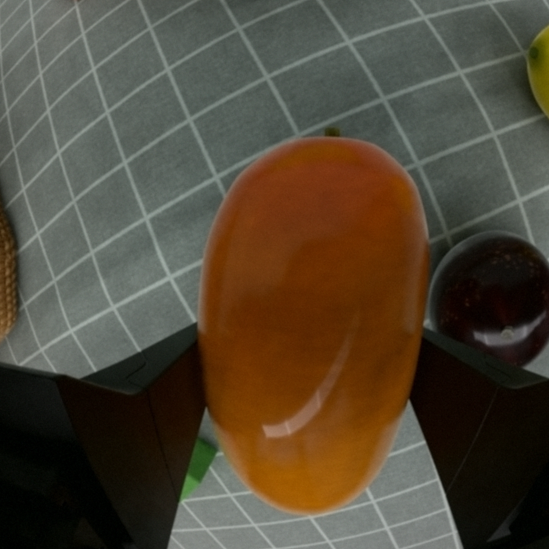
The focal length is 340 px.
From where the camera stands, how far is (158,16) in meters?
0.16

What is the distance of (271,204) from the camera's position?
63 mm

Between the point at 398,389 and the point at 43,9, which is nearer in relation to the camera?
the point at 398,389

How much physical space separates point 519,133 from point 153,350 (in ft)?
0.63

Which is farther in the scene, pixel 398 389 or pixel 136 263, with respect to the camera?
pixel 136 263

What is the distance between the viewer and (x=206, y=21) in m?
0.15

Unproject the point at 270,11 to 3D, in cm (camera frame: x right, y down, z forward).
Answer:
(-0.4, -14.6, 14.8)

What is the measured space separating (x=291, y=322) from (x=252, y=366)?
12 mm

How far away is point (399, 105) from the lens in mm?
146

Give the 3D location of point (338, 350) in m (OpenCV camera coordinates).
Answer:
(0.012, 0.014, 0.061)

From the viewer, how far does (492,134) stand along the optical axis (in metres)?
0.14

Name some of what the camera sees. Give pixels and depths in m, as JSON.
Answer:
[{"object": "orange mango", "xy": [343, 299], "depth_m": 0.060}]

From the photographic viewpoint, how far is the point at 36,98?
184 mm

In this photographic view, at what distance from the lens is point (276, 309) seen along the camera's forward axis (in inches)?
2.40

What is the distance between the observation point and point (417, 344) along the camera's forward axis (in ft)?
0.24

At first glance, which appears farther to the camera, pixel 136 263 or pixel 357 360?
pixel 136 263

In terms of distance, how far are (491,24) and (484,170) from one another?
3.56 inches

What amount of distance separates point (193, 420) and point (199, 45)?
0.612ft
